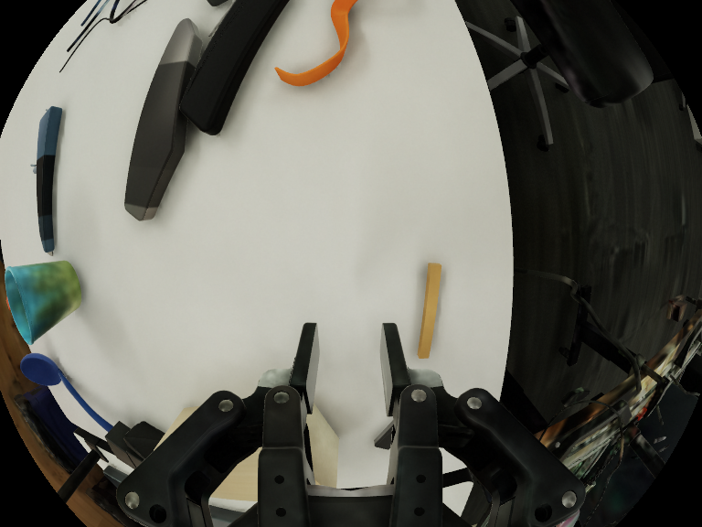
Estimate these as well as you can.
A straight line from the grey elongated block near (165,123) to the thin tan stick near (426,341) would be 216 millimetres long.
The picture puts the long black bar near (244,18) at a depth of 100 millimetres.
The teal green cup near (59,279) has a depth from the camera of 125 millimetres.
